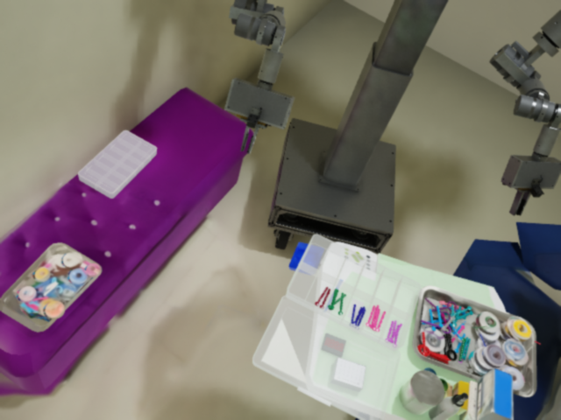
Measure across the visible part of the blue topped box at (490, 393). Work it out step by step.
True size: about 7.7 cm
Opposite edges: (477, 394), (512, 393)
Apparent size = sqrt((512 - 477)^2 + (394 - 393)^2) = 35 px
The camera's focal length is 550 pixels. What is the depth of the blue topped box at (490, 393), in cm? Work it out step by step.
Distance = focal length * true size / apparent size = 550 * 7.7 / 35 = 121.0 cm
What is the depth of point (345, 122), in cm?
216.5
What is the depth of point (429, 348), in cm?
132.2
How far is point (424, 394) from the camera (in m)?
1.19
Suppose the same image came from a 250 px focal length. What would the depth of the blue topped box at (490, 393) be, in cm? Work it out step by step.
Distance = focal length * true size / apparent size = 250 * 7.7 / 35 = 55.0 cm
